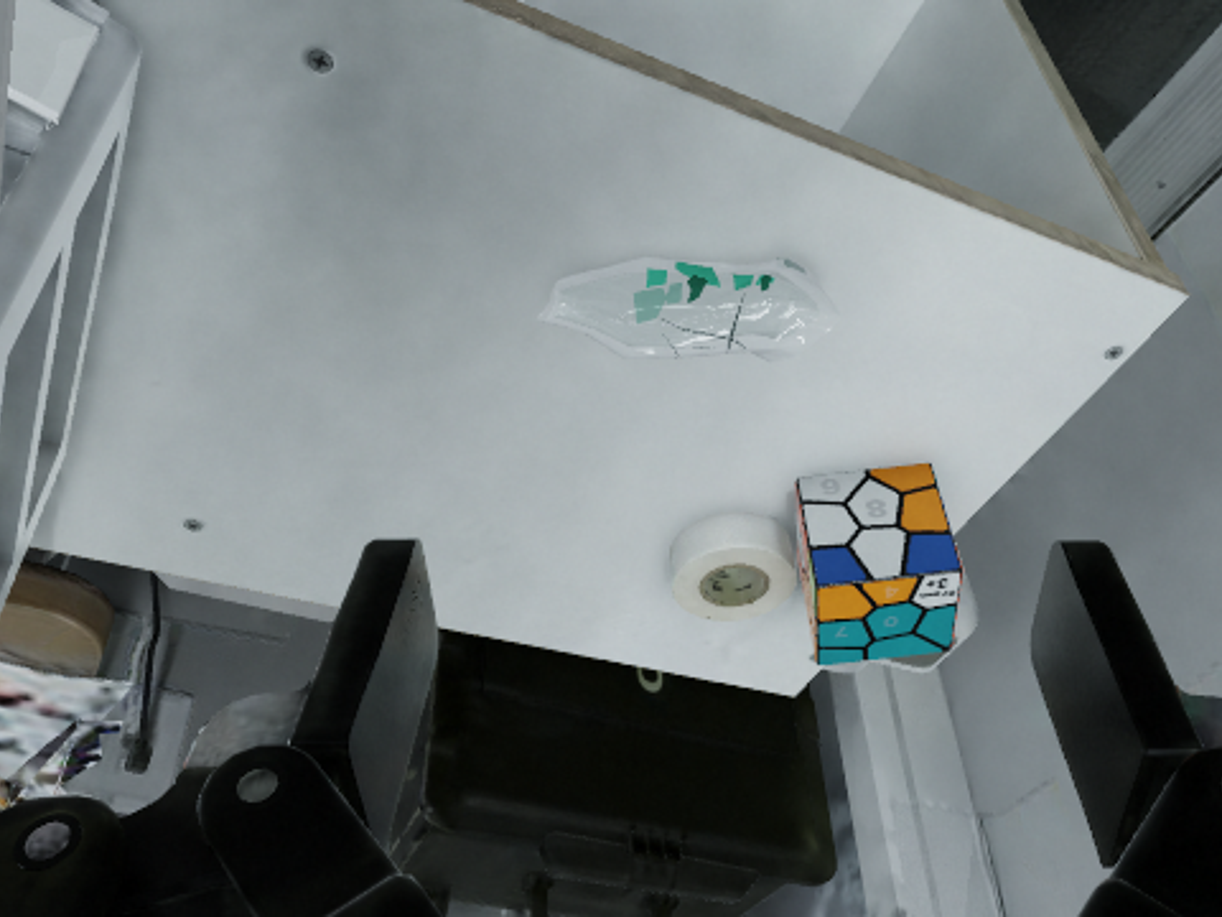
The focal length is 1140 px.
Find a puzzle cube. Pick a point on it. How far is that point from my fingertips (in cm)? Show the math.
Where the fingertips would meet: at (731, 527), depth ≈ 17.1 cm
Puzzle cube: at (884, 523), depth ≈ 45.7 cm
Ahead = object depth − fingertip depth = 45.7 − 17.1 = 28.6 cm
Right of the fingertips ≈ 7.0 cm
Down from the fingertips ≈ 1.6 cm
Distance = √(ahead² + right² + down²) = √(28.6² + 7.0² + 1.6²) = 29.5 cm
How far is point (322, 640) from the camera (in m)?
1.451
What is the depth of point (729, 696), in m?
1.384
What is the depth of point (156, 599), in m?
1.329
